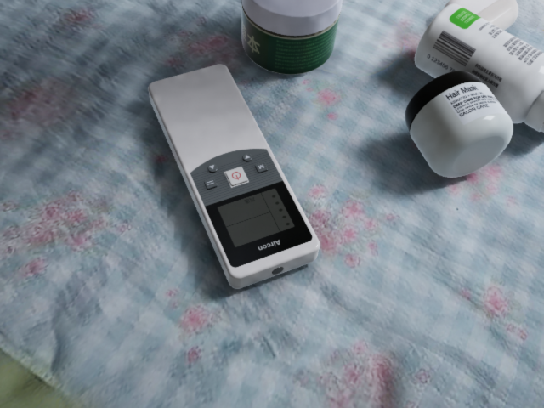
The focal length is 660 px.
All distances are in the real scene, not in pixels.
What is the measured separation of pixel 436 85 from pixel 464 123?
0.032m

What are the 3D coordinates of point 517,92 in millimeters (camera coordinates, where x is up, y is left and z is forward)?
(70, -153, 411)

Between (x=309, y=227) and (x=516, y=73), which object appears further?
(x=516, y=73)

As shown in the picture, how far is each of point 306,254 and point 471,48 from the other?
0.579ft

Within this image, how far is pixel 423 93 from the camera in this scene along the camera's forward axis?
395mm

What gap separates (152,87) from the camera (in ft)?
1.382

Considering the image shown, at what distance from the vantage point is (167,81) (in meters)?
0.425

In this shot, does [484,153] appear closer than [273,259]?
No

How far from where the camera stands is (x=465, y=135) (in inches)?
14.79

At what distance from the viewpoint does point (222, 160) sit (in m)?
0.393

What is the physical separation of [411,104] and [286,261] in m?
0.128

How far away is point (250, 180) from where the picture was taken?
386 millimetres

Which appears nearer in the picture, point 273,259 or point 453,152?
point 273,259

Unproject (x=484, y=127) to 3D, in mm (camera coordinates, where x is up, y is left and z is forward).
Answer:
(44, -121, 375)

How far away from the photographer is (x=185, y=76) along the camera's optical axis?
428 millimetres

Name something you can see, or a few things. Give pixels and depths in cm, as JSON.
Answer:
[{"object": "green jar", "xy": [266, 56], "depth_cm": 44.8}, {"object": "white remote", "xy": [224, 195], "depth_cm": 38.0}]

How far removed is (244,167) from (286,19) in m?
0.101

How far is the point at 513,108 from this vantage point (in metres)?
0.417
